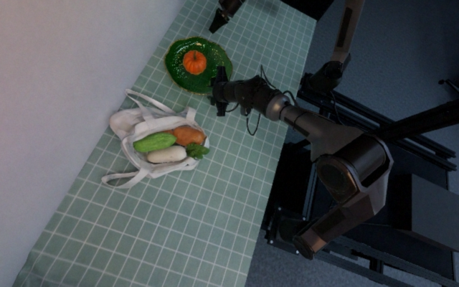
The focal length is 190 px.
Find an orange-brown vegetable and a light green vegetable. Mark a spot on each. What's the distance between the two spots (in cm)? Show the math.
Orange-brown vegetable: at (196, 136), depth ≈ 55.4 cm
Light green vegetable: at (146, 146), depth ≈ 52.8 cm
Difference across the image ≈ 14.0 cm
Depth difference = 55.4 - 52.8 = 2.6 cm
Total distance = √(difference across the image² + depth difference²) = √(14.0² + 2.6²) = 14.2 cm
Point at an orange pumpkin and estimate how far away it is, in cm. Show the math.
Position in the image: (196, 62)
Edge pixels: (183, 62), (206, 62)
Apparent size = 206 - 183 = 23 px
Physical size ≈ 8.3 cm
Depth = focal length × physical size / apparent size = 190 × 8.3 / 23 = 68.6 cm
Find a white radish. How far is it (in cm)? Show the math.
Position in the image: (173, 153)
Edge pixels: (147, 155), (209, 149)
Apparent size = √((209 - 147)² + (155 - 149)²) = 62 px
Physical size ≈ 18.4 cm
Depth = focal length × physical size / apparent size = 190 × 18.4 / 62 = 56.4 cm
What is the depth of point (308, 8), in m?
1.865
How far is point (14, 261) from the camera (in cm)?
42.8
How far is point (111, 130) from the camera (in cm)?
58.7
